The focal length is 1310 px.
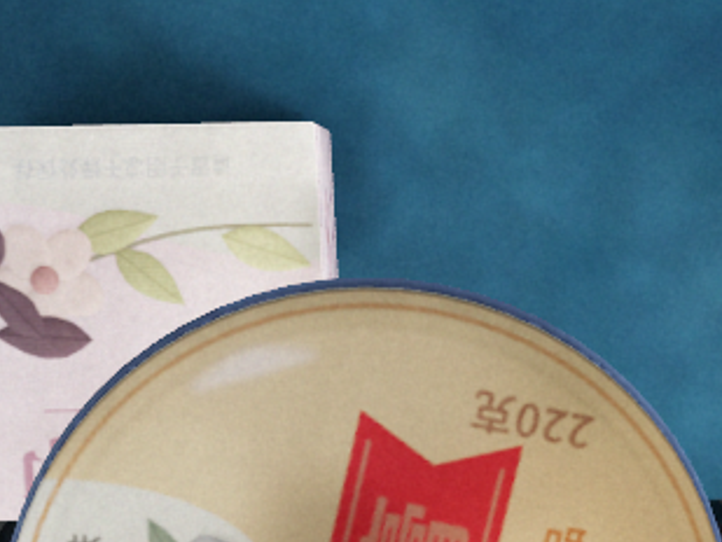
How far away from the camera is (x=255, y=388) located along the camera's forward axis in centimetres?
13.2

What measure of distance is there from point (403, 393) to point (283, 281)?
0.079 meters

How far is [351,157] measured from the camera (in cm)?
25.7

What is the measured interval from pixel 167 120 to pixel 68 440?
133mm

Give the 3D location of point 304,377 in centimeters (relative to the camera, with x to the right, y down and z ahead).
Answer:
(-0.6, 1.1, 13.2)

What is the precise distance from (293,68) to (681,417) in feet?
0.338

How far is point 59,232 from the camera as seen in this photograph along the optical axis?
0.684 feet

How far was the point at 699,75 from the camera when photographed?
10.06 inches

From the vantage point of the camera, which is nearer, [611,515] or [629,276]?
[611,515]

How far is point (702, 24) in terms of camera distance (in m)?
0.255

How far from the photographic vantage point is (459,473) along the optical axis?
13.3cm

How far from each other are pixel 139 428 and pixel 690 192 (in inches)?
6.12

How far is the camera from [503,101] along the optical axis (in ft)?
0.841

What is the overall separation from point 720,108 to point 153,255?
117mm

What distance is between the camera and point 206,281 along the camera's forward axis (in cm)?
20.9

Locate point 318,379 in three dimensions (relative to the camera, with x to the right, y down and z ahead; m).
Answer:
(-0.004, 0.011, 0.132)

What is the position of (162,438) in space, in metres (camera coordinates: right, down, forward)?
(-0.020, 0.017, 0.133)

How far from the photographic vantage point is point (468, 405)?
132 mm

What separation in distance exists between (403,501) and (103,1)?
0.152m
